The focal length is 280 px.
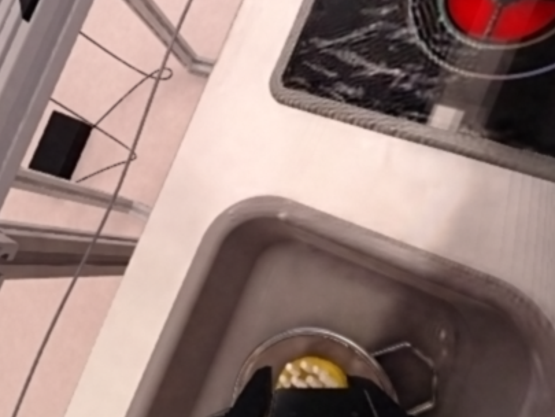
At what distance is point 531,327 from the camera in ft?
0.328

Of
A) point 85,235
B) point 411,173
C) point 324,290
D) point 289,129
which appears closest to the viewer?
point 411,173

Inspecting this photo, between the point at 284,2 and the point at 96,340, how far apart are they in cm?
23.8

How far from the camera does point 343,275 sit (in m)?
0.186

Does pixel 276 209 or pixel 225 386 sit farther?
pixel 225 386

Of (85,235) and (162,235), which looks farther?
(85,235)

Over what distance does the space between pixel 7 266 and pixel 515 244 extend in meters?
0.347

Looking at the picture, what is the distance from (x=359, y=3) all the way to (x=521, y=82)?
0.093 meters

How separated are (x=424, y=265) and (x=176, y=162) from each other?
0.154 meters

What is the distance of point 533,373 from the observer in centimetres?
9.8

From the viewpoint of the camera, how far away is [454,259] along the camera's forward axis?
4.73 inches

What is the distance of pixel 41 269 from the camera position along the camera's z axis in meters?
0.260

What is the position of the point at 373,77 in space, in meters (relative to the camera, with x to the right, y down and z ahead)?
(0.051, -0.067, 0.148)

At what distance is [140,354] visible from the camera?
0.531 ft

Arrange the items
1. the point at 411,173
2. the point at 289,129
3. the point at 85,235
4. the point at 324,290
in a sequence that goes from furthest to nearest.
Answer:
the point at 85,235, the point at 324,290, the point at 289,129, the point at 411,173

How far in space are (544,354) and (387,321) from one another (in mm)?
83

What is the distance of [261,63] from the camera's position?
17.7 centimetres

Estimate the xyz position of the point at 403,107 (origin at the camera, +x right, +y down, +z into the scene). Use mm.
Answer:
(64, -50, 139)

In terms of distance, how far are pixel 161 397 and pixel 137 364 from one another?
0.024 m

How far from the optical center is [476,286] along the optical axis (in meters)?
0.109

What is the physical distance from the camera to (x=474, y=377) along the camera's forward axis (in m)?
0.132

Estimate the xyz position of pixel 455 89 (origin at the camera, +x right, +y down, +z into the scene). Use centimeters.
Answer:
(8.7, -5.7, 13.3)
